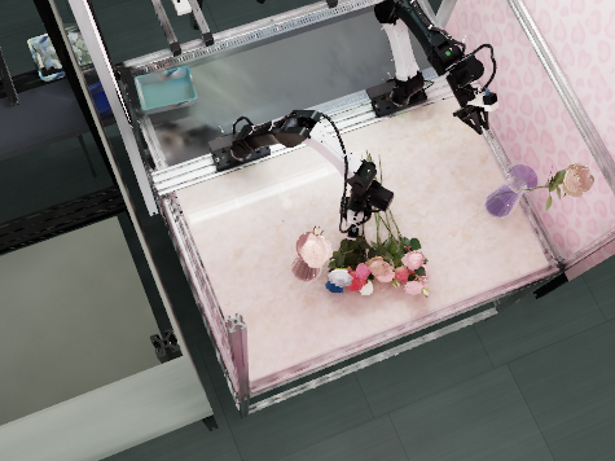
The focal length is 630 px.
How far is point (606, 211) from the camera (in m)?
1.92
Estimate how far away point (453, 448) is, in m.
2.74
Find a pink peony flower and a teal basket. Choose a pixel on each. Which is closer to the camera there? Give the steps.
Pink peony flower: at (417, 263), depth ≈ 199.6 cm
Teal basket: at (150, 89), depth ≈ 222.1 cm
Comparison: 199.6 < 222.1
Closer to the camera: pink peony flower
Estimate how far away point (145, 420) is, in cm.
156.2
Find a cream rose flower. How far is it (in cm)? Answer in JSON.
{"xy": [583, 178], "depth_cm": 172.1}
